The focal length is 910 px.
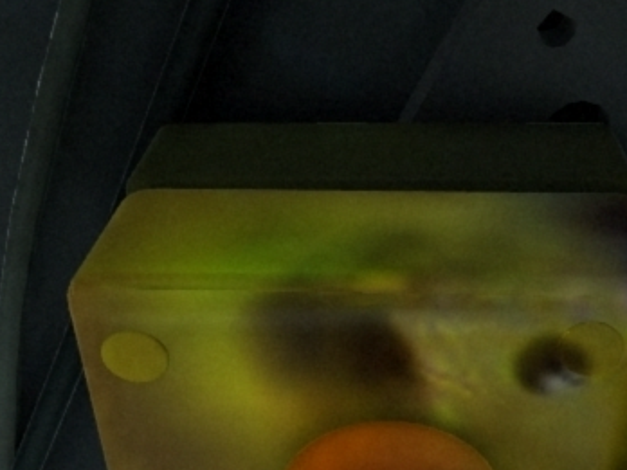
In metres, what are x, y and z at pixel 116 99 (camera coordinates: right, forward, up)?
(-0.035, 0.163, 0.023)

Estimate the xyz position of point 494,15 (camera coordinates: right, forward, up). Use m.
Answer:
(0.028, 0.145, 0.033)

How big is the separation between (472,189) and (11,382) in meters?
0.106

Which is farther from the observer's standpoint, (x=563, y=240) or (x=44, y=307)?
(x=44, y=307)

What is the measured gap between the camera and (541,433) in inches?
4.54

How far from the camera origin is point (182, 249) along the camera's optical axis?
0.378ft

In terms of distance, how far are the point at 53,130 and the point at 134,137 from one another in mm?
14

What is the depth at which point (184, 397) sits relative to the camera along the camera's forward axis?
11.5cm

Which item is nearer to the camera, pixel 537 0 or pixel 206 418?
pixel 206 418

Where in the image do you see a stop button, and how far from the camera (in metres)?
[339,436], 0.112 metres

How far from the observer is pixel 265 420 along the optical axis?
0.381 ft

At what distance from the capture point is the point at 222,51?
15.8 cm

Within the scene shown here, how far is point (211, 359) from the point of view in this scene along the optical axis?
0.112 m

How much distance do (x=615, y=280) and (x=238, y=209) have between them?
0.050 metres

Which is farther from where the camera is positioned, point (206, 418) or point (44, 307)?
point (44, 307)

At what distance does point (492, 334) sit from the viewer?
0.108 m

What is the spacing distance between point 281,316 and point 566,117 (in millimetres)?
77

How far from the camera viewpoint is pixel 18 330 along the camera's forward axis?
17.9cm
